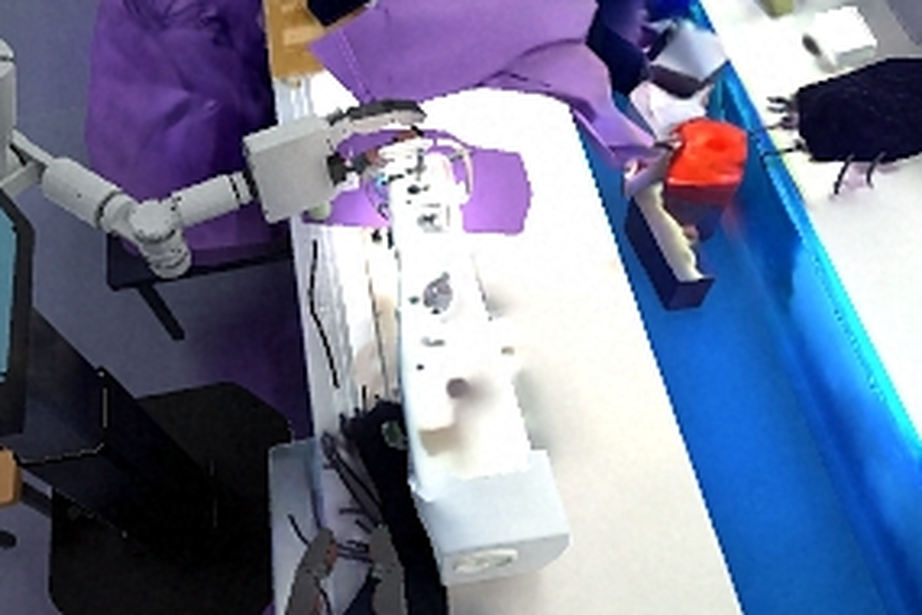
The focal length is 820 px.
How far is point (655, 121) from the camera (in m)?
1.50
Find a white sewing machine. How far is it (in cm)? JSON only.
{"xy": [470, 496], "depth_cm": 92.6}
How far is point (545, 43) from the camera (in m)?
1.48
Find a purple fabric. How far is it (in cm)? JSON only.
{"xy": [415, 56], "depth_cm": 150.4}
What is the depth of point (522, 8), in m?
1.52
